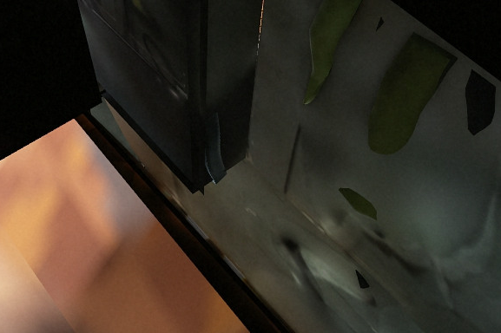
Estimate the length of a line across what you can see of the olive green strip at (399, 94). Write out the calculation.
True span ~ 7.2 cm
Edges: (380, 83), (423, 109)
Apparent span = sqrt((423 - 380)**2 + (109 - 83)**2) = 50 px
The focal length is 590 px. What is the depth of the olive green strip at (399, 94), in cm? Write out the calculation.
Depth = focal length * true span / apparent span = 590 * 7.2 / 50 = 85.0 cm
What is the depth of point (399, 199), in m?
1.000
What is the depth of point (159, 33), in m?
1.038
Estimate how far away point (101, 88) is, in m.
1.461
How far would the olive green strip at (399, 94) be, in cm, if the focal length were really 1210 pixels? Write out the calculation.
Depth = focal length * true span / apparent span = 1210 * 7.2 / 50 = 174.2 cm
